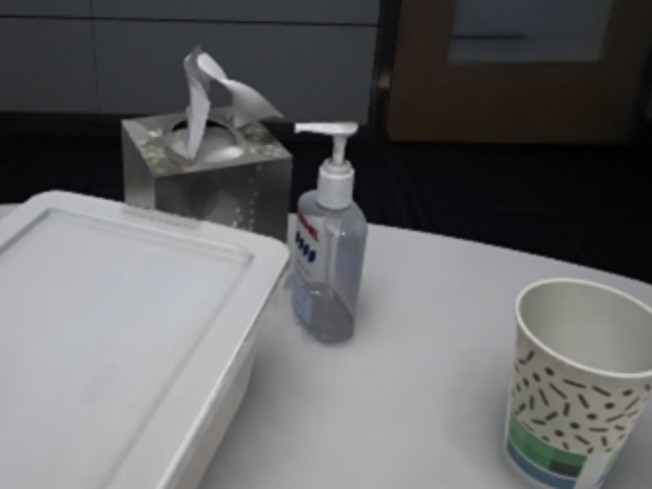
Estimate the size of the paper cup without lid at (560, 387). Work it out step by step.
True span ≈ 13.1 cm
Endpoints: (512, 469), (618, 291)
Apparent span = √((618 − 512)² + (469 − 291)²) = 207 px
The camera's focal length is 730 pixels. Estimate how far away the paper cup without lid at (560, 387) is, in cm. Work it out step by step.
Depth = focal length × true span / apparent span = 730 × 13.1 / 207 = 46.2 cm
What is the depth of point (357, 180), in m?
2.334
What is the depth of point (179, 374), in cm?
37.8
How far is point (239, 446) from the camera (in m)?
0.483
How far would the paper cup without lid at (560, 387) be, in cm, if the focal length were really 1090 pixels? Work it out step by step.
Depth = focal length × true span / apparent span = 1090 × 13.1 / 207 = 69.0 cm
